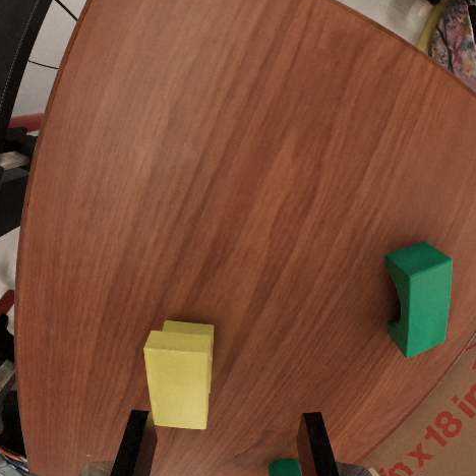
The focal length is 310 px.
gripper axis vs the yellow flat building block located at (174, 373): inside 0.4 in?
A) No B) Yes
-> A)
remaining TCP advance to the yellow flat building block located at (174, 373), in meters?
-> 0.023 m.
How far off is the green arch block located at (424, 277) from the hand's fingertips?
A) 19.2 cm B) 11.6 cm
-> B)
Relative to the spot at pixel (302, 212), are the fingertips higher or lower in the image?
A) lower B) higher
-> A)
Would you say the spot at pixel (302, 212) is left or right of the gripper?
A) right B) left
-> A)
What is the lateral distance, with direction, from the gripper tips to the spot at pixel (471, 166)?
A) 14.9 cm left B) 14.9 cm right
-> B)
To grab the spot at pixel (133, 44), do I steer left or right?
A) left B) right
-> A)
